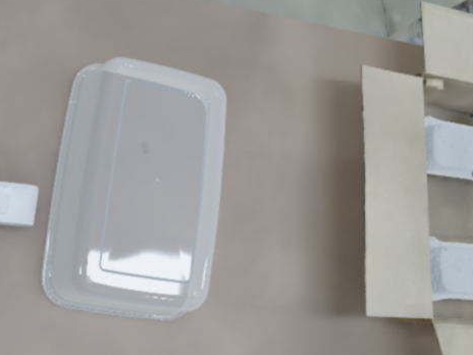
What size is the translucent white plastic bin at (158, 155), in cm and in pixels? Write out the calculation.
Actual size ≈ 31.4 cm
Edges: (119, 315), (155, 64)
Size in the image = √((155 − 119)² + (315 − 64)²) = 254 px
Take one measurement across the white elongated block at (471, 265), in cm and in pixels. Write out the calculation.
Actual size ≈ 8.3 cm
Edges: (471, 243), (471, 299)
Size in the image = 299 − 243 = 56 px
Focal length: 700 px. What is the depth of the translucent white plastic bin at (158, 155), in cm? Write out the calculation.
Depth = focal length × actual size ÷ size in the image = 700 × 31.4 ÷ 254 = 86.5 cm
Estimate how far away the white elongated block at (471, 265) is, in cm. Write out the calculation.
Depth = focal length × actual size ÷ size in the image = 700 × 8.3 ÷ 56 = 103.8 cm
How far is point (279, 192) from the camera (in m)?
1.021
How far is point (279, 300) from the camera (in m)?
0.984
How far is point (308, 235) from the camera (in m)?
1.024
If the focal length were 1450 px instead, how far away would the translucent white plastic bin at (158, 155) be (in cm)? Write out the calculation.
Depth = focal length × actual size ÷ size in the image = 1450 × 31.4 ÷ 254 = 179.3 cm
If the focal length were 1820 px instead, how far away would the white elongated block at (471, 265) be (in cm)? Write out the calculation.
Depth = focal length × actual size ÷ size in the image = 1820 × 8.3 ÷ 56 = 269.8 cm
